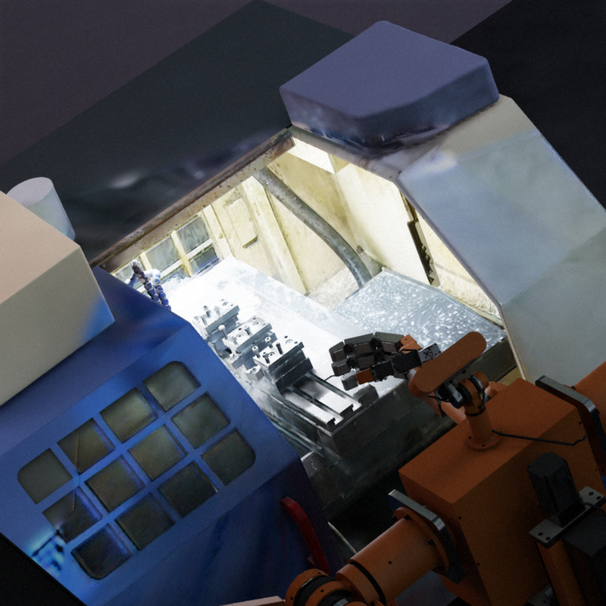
Measured in 3D, the distance from the metal block at (287, 370) to pixel (211, 538) is 0.65 m.
Of the metal block at (287, 370) and pixel (327, 215), the lower depth value goes to the metal block at (287, 370).
The distance from the camera to pixel (313, 561) is 4.44 m.
The depth at the blue-grey box at (408, 72) is 4.75 m.
By my estimate, pixel (451, 381) is 3.99 m from the camera.
distance from pixel (218, 455) to the blue-grey box at (408, 72) is roughly 0.94 m
The distance between the lens and pixel (211, 538) is 4.34 m.
